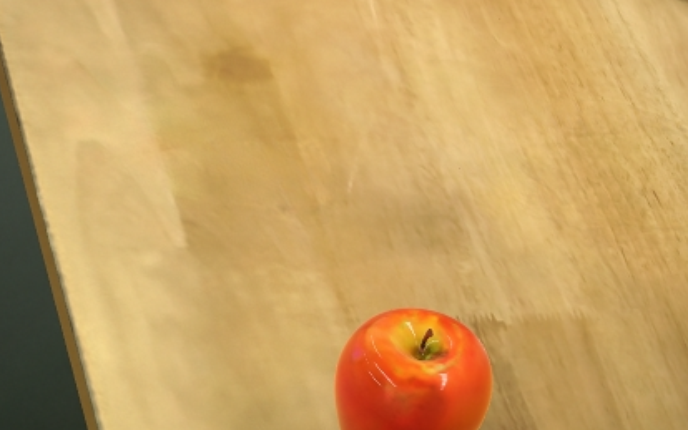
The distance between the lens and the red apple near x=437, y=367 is 1.38 meters.
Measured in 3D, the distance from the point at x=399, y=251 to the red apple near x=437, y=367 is 0.18 meters.
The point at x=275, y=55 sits 1.65 meters from the camera.
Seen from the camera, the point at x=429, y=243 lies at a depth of 1.56 meters.
